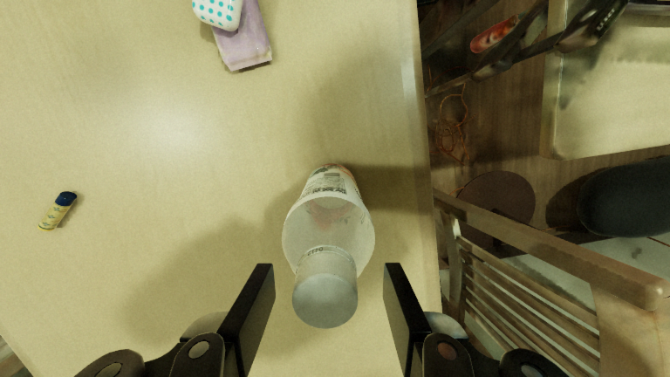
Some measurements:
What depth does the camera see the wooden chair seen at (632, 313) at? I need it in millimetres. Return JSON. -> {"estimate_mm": 257}
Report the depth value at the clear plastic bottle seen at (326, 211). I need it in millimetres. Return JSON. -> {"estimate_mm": 127}
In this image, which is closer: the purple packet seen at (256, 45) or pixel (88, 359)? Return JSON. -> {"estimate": "purple packet seen at (256, 45)"}
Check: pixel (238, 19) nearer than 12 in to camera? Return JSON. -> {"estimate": true}
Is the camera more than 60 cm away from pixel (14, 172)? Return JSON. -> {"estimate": false}
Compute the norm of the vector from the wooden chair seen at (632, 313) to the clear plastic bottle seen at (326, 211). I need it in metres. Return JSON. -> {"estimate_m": 0.416}
